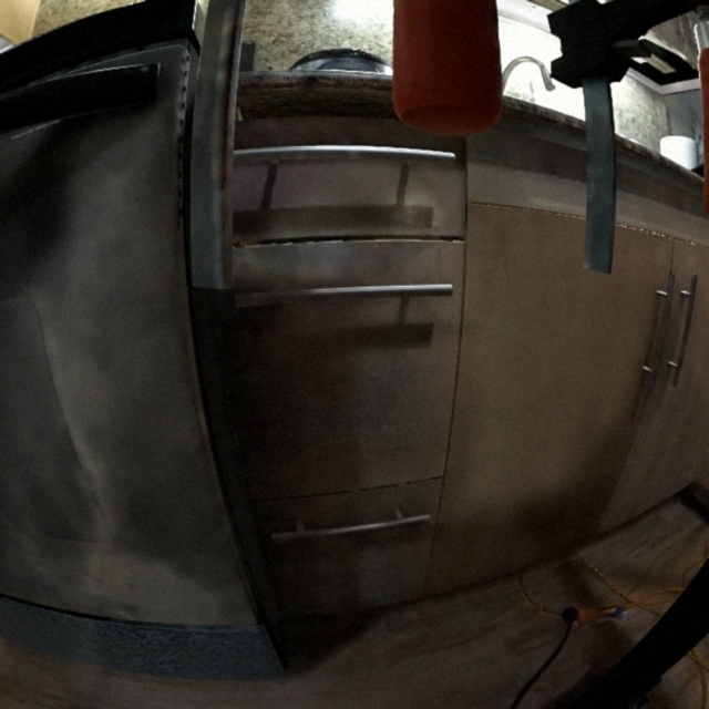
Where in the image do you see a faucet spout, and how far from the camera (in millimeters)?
(550, 88), 595 millimeters

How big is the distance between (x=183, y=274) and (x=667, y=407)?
803mm

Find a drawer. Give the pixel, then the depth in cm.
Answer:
(367,391), 38.7 cm

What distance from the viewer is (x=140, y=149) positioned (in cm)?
19.3

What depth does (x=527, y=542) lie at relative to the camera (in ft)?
1.79

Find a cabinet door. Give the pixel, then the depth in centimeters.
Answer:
[546,418], 44.9 centimeters

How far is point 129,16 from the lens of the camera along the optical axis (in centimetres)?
14.8

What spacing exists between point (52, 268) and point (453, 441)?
0.45 m

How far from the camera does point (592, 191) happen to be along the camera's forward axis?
13.9cm

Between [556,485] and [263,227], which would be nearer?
[263,227]

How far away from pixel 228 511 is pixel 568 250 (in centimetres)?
48.0

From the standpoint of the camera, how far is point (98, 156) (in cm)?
18.6

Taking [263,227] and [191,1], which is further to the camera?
[263,227]

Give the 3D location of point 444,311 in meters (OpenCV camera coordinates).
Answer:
(0.095, -0.045, 0.373)

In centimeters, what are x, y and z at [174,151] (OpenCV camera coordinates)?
(-12.4, -14.0, 20.2)

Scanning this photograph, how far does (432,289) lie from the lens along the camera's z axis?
0.33 metres

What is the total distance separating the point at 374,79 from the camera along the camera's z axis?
0.26 metres

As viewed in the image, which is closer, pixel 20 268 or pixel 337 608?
pixel 20 268

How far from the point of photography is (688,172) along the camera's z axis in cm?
33.6

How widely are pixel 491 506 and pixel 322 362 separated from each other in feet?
1.14
